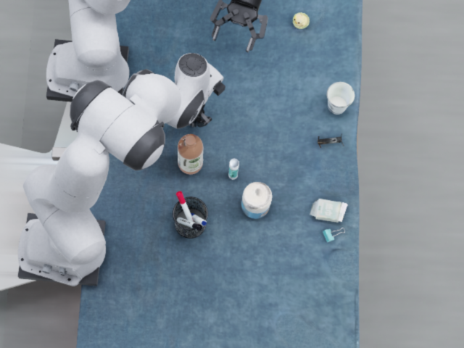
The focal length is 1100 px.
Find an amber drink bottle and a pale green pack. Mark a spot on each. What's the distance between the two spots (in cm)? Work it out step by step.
Amber drink bottle: pixel (189, 143), depth: about 277.1 cm
Pale green pack: pixel (333, 211), depth: about 289.3 cm
Offset across the image: about 41.3 cm
Depth offset = 289.3 - 277.1 = 12.2 cm
Total distance = sqrt(offset across the image^2 + depth offset^2) = sqrt(41.3^2 + 12.2^2) = 43.1 cm
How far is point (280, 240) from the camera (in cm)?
288.9
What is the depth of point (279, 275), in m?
2.859
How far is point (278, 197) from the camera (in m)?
2.926
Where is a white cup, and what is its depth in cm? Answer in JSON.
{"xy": [338, 102], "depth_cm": 301.3}
